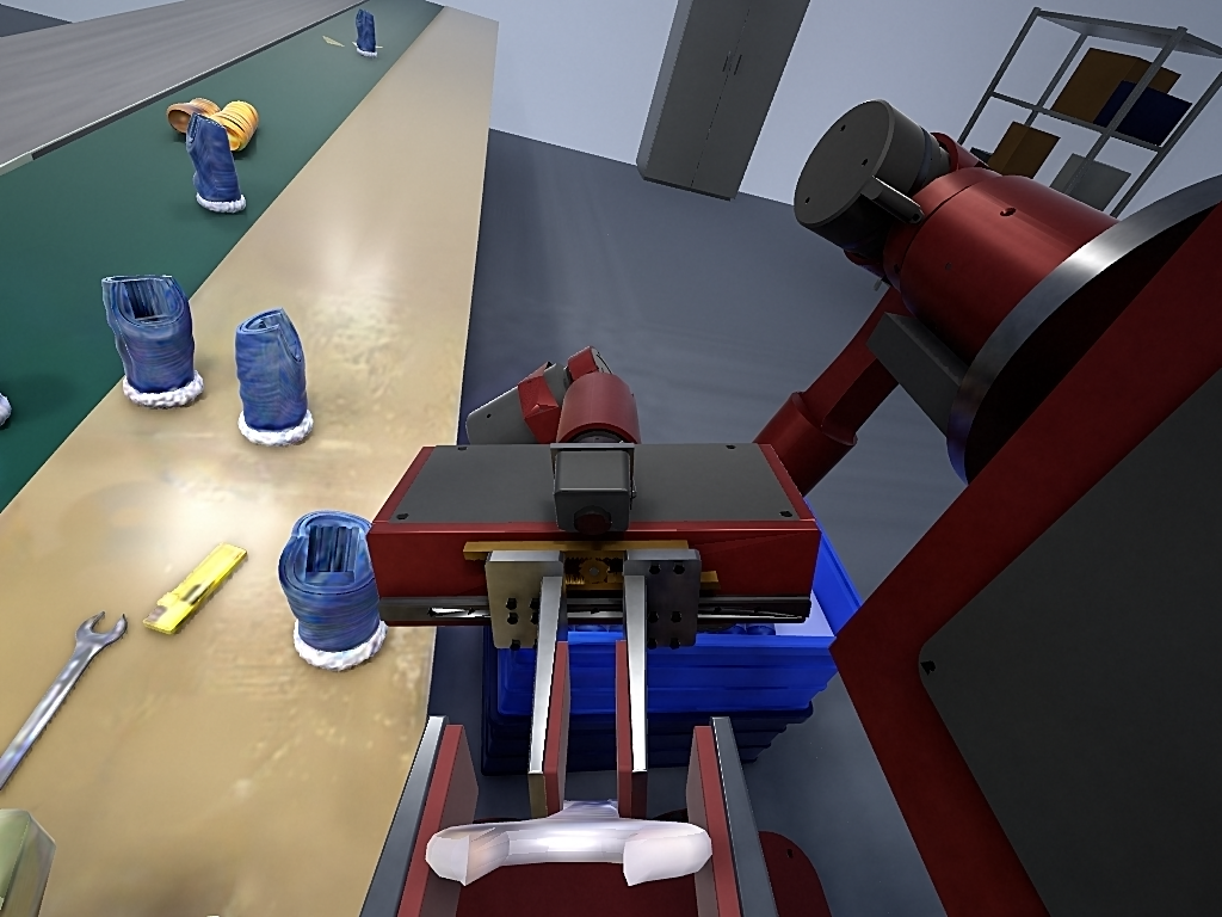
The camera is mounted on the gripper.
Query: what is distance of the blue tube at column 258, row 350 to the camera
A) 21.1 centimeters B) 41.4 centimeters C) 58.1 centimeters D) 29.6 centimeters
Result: C) 58.1 centimeters
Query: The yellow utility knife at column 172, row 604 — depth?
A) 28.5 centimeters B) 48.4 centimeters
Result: B) 48.4 centimeters
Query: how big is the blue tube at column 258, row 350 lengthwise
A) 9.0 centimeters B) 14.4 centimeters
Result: B) 14.4 centimeters
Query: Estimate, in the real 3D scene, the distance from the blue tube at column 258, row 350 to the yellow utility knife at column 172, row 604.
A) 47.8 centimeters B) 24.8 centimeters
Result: B) 24.8 centimeters
